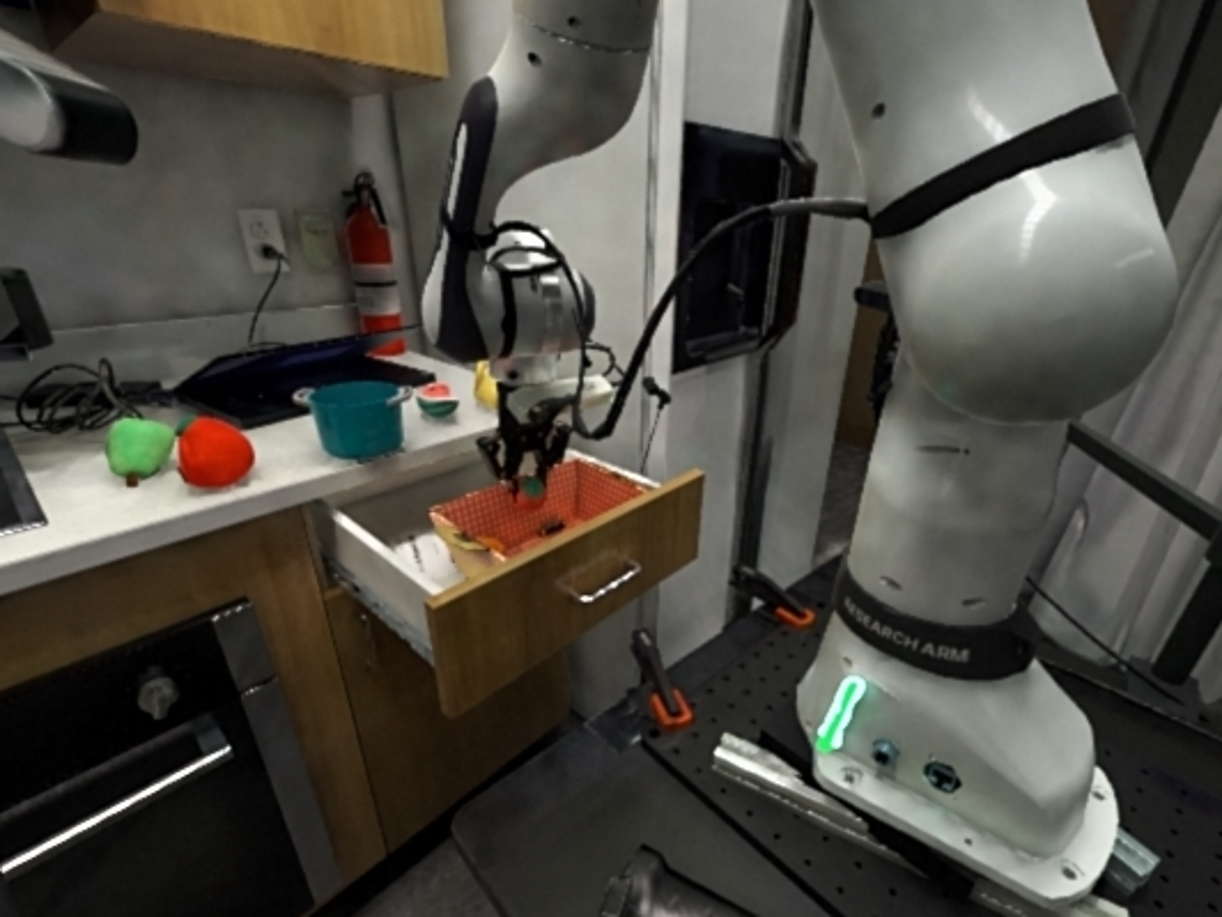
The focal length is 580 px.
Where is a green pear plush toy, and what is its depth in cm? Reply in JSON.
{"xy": [138, 447], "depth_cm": 69.1}
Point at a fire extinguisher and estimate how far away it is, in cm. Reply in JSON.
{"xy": [370, 288], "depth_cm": 122.0}
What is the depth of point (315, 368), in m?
1.112
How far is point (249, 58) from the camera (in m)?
0.865
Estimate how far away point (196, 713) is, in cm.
70.8
